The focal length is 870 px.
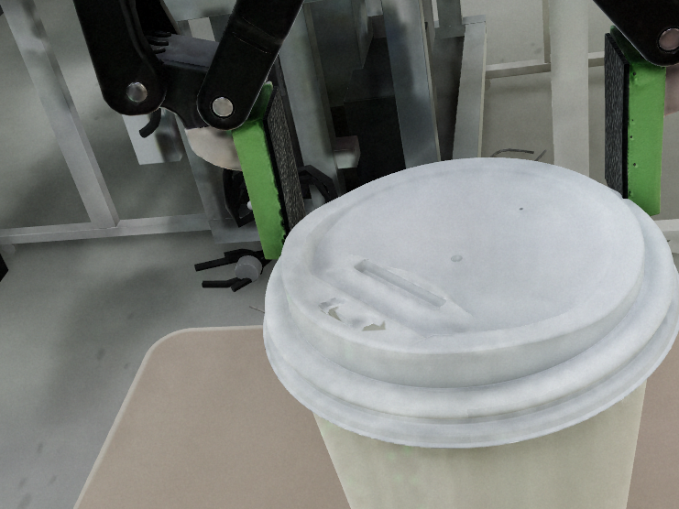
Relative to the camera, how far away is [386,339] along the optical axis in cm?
16.6

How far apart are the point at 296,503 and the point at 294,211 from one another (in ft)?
0.81

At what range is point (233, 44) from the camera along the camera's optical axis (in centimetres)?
18.4

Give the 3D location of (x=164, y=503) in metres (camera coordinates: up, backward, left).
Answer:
(-0.130, -0.442, 0.091)

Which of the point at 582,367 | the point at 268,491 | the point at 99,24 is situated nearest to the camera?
the point at 582,367

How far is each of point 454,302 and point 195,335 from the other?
0.40 meters

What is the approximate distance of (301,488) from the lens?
43.5 cm

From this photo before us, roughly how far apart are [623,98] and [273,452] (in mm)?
318

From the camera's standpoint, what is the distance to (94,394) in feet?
6.31

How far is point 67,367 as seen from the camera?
2.02 m

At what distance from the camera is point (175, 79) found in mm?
194

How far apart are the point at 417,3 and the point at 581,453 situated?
1583mm

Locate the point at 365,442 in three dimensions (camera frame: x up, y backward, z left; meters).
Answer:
(-0.040, -0.181, -0.005)

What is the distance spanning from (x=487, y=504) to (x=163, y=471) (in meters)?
0.31

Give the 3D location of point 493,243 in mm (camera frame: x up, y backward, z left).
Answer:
(2, -195, -34)

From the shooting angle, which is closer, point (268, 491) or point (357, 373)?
point (357, 373)

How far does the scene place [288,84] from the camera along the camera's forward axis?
1810mm

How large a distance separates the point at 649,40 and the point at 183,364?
40.2 centimetres

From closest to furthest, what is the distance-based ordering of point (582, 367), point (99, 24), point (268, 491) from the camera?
point (582, 367), point (99, 24), point (268, 491)

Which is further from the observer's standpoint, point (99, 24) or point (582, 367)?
point (99, 24)

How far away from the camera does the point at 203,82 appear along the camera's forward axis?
19.0 cm

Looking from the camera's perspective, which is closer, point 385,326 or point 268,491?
point 385,326

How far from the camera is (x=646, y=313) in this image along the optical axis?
0.17 metres
